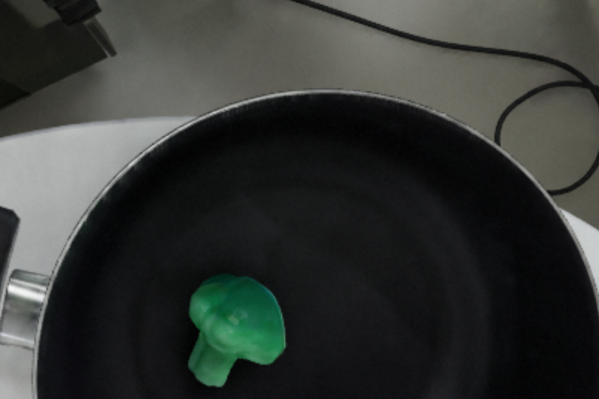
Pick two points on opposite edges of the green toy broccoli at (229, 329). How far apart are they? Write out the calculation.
Actual size: about 4.3 cm
Endpoints: (198, 329), (284, 331)
Apparent size = sqrt((284 - 198)^2 + (331 - 329)^2) = 86 px
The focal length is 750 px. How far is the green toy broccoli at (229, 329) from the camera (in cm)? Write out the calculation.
Distance = focal length * actual size / apparent size = 750 * 4.3 / 86 = 37.5 cm
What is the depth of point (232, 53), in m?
1.131
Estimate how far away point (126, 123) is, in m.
0.402
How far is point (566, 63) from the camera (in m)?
1.152
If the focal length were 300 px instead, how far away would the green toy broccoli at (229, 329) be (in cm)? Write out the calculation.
Distance = focal length * actual size / apparent size = 300 * 4.3 / 86 = 15.0 cm
